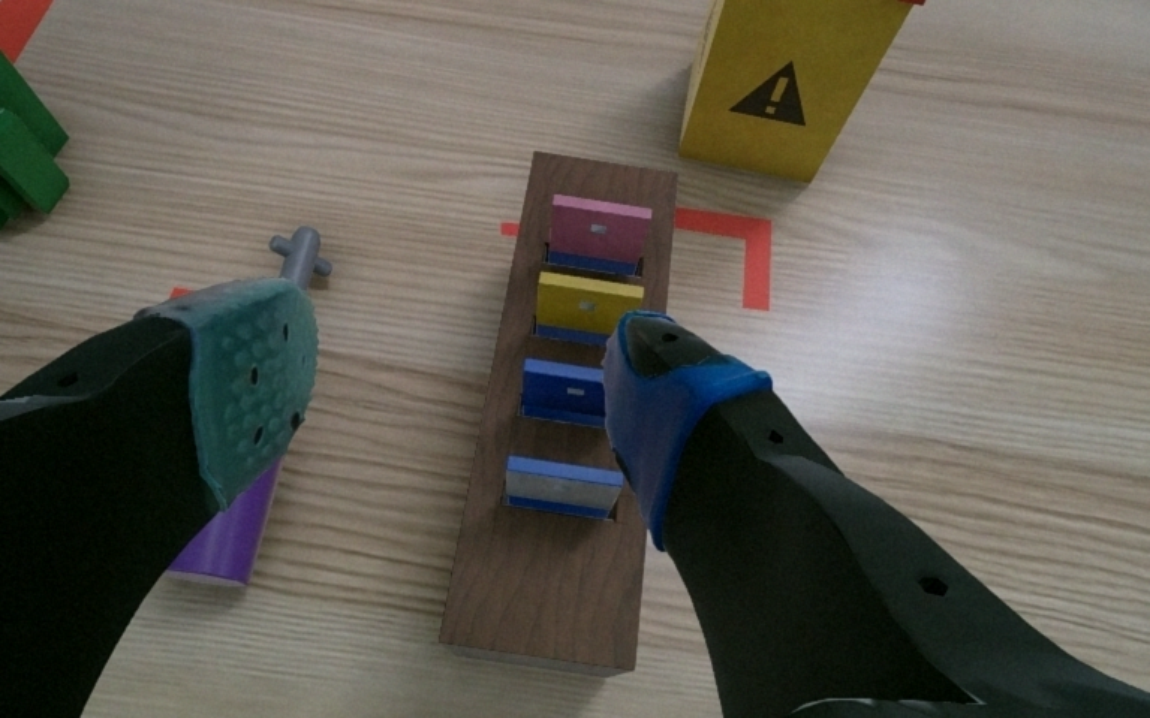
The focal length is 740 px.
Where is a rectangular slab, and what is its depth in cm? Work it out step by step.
Position in the image: (598, 228)
Opposite edges: (551, 228), (643, 242)
Size in pixels = √((643 − 551)² + (242 − 228)²) = 93 px
Physical size ≈ 2.6 cm
Distance = focal length × physical size / size in pixels = 740 × 2.6 / 93 = 20.7 cm
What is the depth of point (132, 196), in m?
0.28
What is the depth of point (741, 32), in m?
0.25
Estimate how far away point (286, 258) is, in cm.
25.4
